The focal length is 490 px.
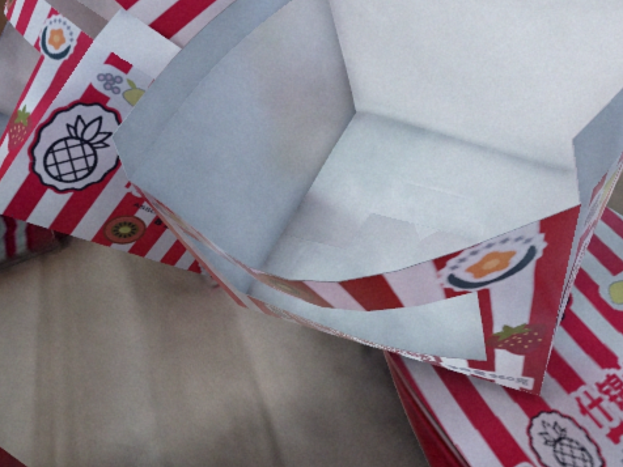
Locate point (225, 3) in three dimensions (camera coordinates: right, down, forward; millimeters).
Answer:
(-59, -160, 351)

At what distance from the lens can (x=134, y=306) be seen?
467 millimetres

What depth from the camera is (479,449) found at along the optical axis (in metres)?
0.268

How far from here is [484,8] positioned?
0.309 meters

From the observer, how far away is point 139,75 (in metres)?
0.339

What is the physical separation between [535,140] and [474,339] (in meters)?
0.178

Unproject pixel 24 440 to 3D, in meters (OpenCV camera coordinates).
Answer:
(-0.218, 0.158, 0.381)

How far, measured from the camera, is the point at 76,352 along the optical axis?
436 mm

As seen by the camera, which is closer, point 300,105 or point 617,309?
point 617,309

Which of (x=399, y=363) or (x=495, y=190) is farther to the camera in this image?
(x=495, y=190)

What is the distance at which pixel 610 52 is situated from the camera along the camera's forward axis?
12.11 inches

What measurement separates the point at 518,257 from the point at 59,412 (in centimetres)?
37.1

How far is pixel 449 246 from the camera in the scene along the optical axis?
351 millimetres

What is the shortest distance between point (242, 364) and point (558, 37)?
1.081ft

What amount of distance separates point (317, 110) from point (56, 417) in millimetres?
317

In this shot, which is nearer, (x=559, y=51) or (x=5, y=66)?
(x=559, y=51)

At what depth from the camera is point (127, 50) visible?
0.334 m
